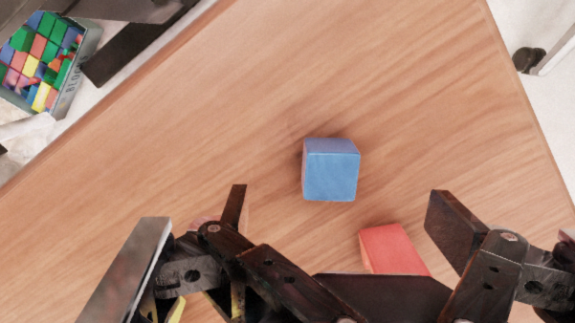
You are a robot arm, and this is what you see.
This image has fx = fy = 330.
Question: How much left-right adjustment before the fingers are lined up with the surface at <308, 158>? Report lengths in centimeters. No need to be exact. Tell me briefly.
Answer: Something like 1 cm left.

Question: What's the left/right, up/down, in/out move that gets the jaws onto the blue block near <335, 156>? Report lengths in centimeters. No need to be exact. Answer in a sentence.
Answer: Move 0 cm right, 1 cm up and 2 cm forward.

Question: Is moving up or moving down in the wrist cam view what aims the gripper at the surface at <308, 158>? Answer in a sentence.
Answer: Go up to aim at the surface at <308, 158>.

